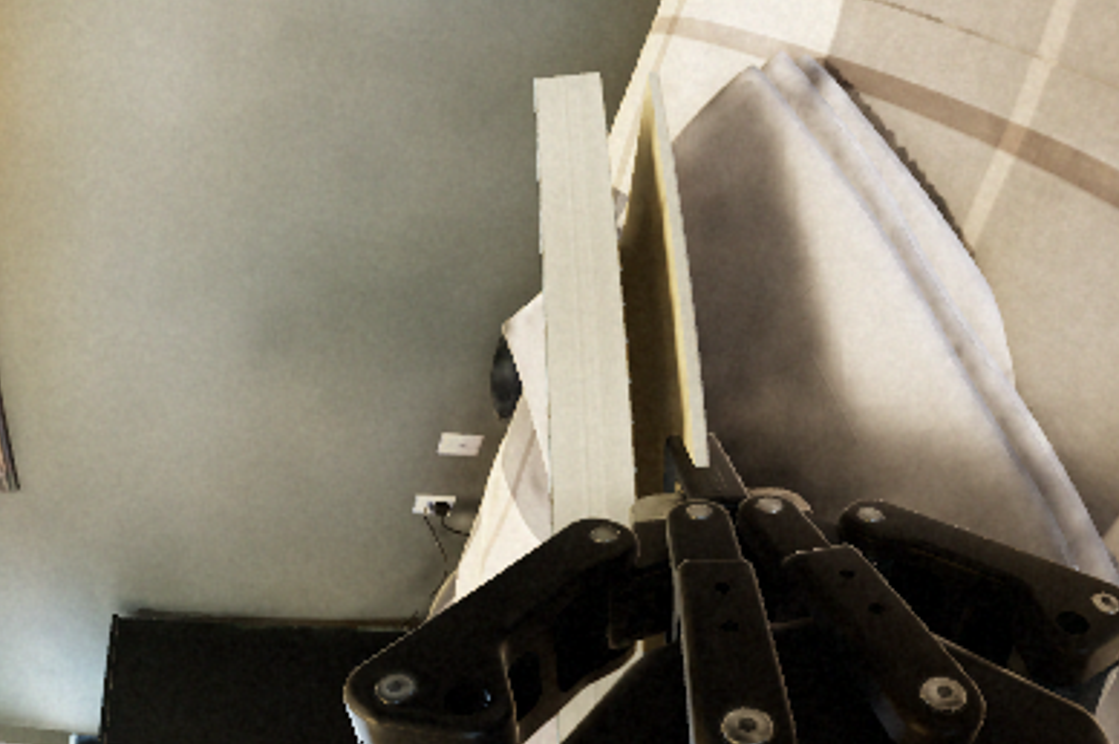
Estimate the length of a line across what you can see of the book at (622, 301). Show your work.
Real size ~ 3.4 cm
Opposite edges: (542, 305), (691, 299)
Apparent size = sqrt((691 - 542)**2 + (305 - 299)**2) = 149 px
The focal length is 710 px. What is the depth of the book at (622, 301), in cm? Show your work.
Depth = focal length * real size / apparent size = 710 * 3.4 / 149 = 16.2 cm
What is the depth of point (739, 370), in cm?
20.8
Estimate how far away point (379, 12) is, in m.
1.159
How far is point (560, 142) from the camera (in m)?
0.170
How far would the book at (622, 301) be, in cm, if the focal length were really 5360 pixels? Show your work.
Depth = focal length * real size / apparent size = 5360 * 3.4 / 149 = 122.3 cm
